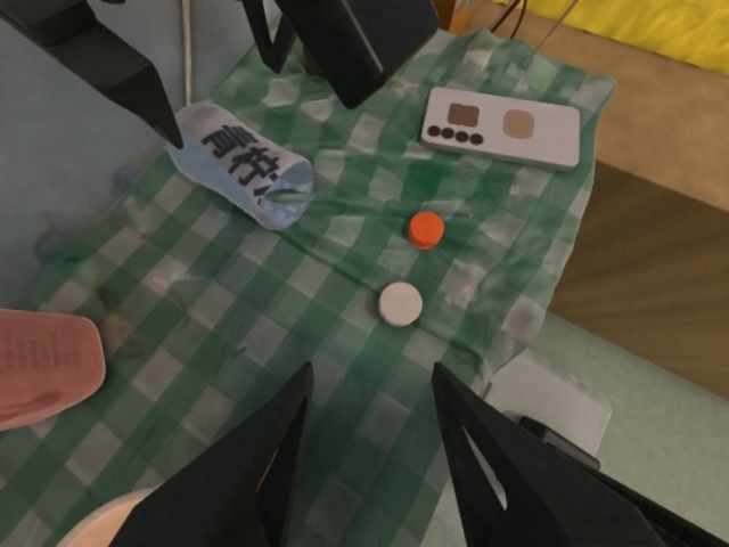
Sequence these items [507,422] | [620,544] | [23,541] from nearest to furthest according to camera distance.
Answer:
[620,544] → [507,422] → [23,541]

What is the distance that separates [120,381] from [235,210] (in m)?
0.18

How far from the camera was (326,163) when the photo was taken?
10.68 inches

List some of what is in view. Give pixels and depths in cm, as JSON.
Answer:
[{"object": "plastic cup", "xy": [251, 173], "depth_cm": 19.5}, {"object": "white rectangular slab", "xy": [542, 139], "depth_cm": 26.5}]

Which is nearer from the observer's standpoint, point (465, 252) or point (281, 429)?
point (281, 429)

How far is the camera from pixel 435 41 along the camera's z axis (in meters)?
0.32

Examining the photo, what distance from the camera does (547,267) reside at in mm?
235

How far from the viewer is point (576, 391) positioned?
626 millimetres

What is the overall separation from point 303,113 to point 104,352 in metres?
0.31

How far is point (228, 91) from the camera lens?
302 millimetres

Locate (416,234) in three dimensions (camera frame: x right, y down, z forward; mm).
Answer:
(48, -36, 232)

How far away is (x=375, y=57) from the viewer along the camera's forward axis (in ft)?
0.24

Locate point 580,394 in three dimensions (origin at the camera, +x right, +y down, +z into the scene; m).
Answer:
(0.534, 0.300, 0.623)

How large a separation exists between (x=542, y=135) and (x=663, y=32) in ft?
1.33

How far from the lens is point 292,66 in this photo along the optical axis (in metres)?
0.31

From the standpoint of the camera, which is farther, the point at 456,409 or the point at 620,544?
the point at 456,409

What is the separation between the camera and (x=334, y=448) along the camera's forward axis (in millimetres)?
202

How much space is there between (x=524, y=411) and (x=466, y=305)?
0.58 metres
